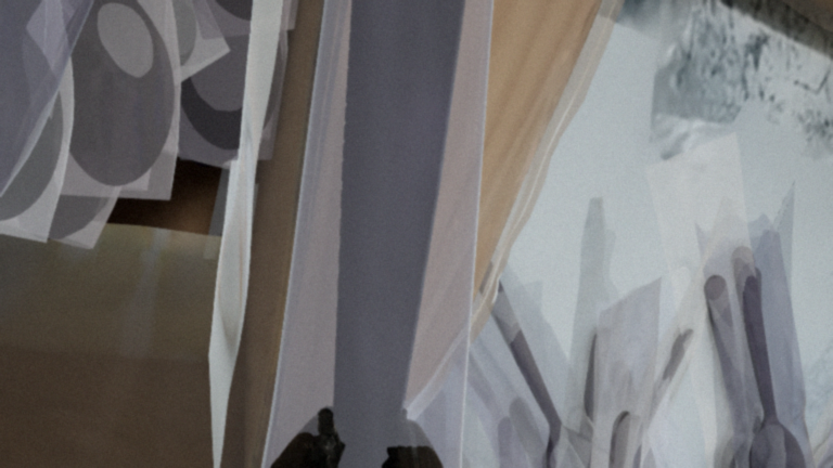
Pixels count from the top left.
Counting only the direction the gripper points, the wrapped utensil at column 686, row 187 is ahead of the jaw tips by 0.232 meters.
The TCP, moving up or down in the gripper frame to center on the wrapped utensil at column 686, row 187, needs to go 0.065 meters down.
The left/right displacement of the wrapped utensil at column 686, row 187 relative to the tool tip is 0.129 meters to the right.
